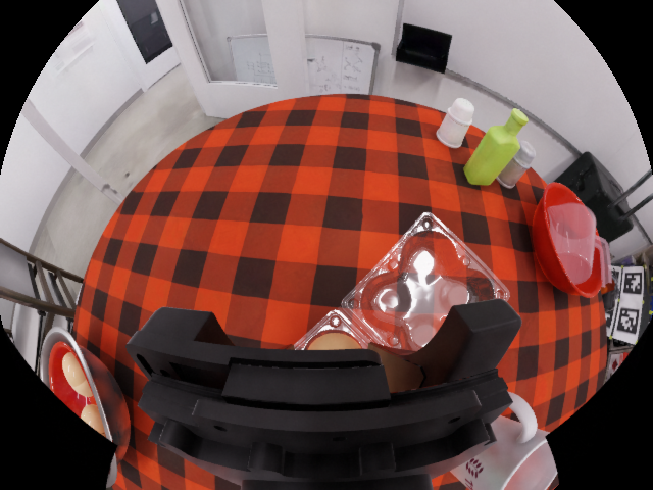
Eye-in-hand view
Of the steel bowl @ x=111, y=386 and the white shaker @ x=454, y=137, the more distant from the viewpoint is the white shaker.
Seen from the camera, the clear plastic jug @ x=566, y=228 lies at a depth of 17.3 centimeters.
Out of point x=218, y=243 and point x=388, y=84, closest to the camera is point x=218, y=243.
Between the green bottle @ x=500, y=153 and point x=463, y=147, the one that lies farther from the camera is point x=463, y=147.
Point x=344, y=1 sits 58.1 centimeters from the camera.
Point x=277, y=201 appears at a camera distance of 25.2 centimeters.
Point x=303, y=222 sits 24.2 centimeters from the camera.
Point x=444, y=62 has a depth from the camera of 59.8 centimeters.
